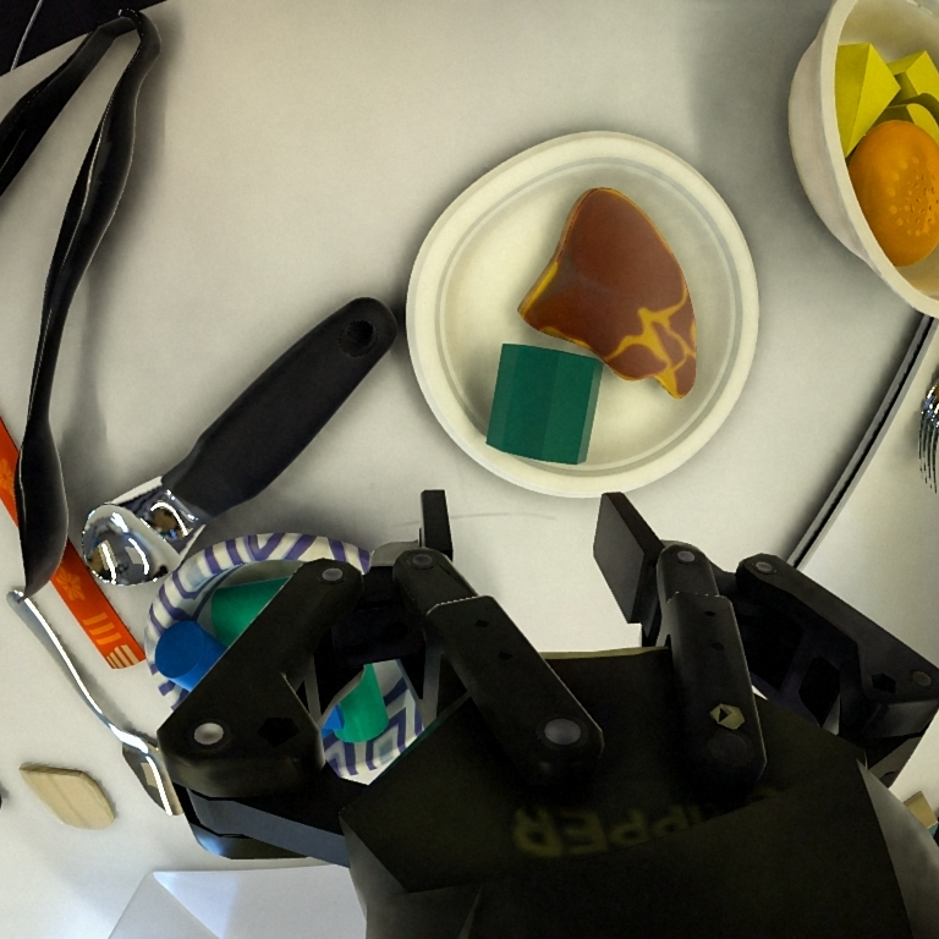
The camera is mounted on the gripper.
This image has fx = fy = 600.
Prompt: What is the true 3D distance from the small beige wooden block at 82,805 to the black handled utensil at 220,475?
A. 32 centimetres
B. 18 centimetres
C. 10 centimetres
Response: A. 32 centimetres

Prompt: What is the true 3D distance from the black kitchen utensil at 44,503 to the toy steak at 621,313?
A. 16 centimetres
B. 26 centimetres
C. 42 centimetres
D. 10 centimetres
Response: B. 26 centimetres

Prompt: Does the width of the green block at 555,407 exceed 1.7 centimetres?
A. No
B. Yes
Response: B. Yes

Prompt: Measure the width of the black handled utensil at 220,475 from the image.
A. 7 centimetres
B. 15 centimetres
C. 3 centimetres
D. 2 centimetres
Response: C. 3 centimetres

